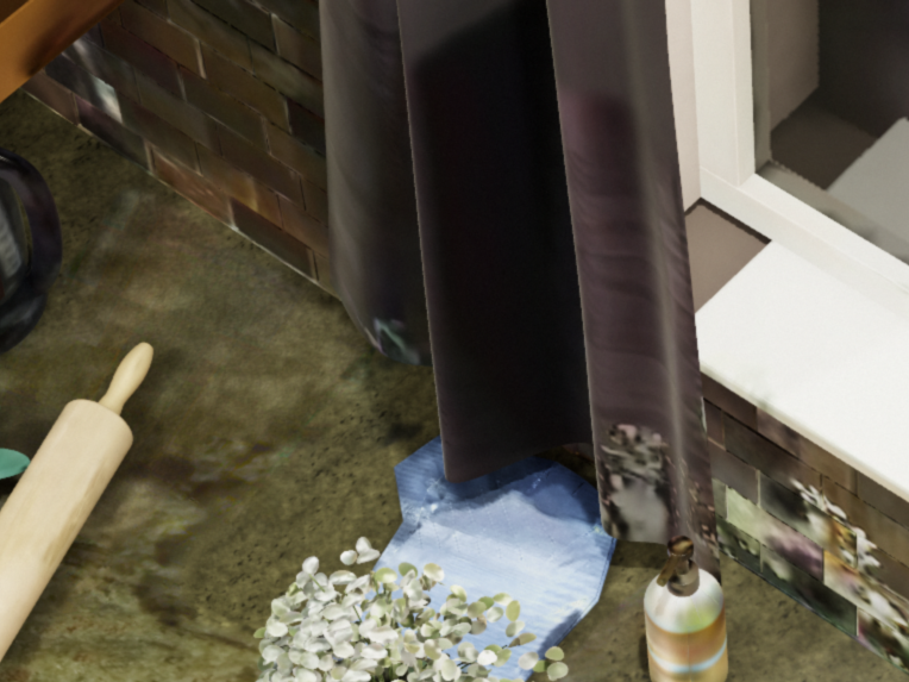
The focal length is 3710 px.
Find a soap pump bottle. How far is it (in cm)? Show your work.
Position in the image: (695, 639)
Edge pixels: (647, 640), (725, 633)
Size in the image = √((725 - 647)² + (640 - 633)²) = 78 px
Real size ≈ 6.1 cm
Distance from the camera = focal length · real size / size in the image = 3710 · 6.1 / 78 = 290.1 cm
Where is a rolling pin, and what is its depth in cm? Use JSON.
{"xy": [13, 565], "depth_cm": 299.1}
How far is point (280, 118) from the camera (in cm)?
305.7
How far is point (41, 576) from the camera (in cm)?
300.8
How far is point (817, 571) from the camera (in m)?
2.942
